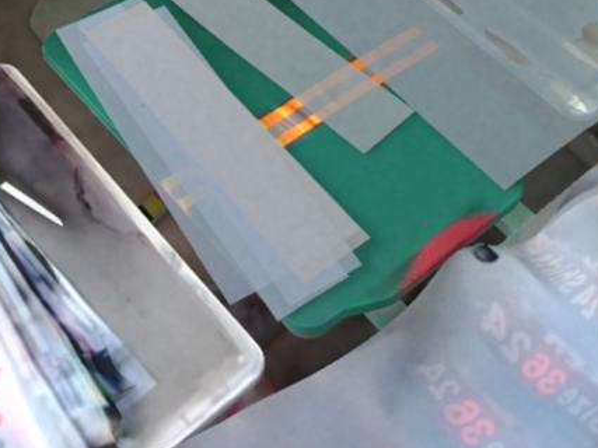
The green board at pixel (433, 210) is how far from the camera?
40.7 in
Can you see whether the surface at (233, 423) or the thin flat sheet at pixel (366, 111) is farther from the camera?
the thin flat sheet at pixel (366, 111)
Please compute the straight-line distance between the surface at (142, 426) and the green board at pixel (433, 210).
16.0 in
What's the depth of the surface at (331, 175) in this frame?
41.7 in
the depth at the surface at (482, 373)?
36.7 in
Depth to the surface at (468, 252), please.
38.0 in
